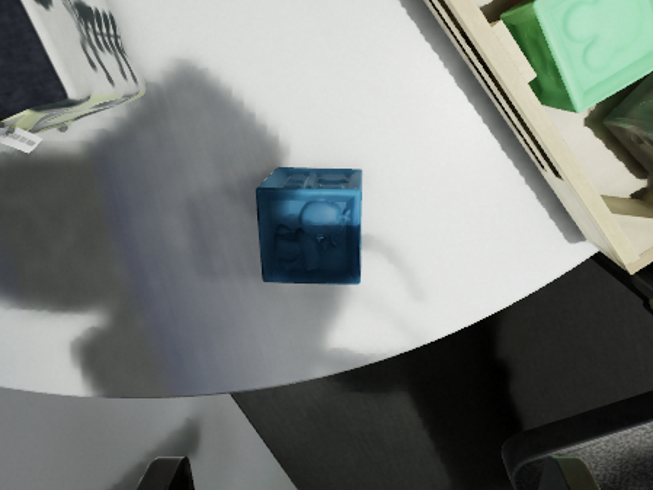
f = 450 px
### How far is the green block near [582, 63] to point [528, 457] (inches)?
~10.6 inches

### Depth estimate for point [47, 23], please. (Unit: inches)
~7.7 inches

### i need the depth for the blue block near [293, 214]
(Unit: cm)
~24.0 centimetres

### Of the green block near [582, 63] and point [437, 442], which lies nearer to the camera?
The green block near [582, 63]

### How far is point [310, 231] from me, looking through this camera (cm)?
~23.9 centimetres

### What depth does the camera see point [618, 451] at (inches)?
~12.1 inches

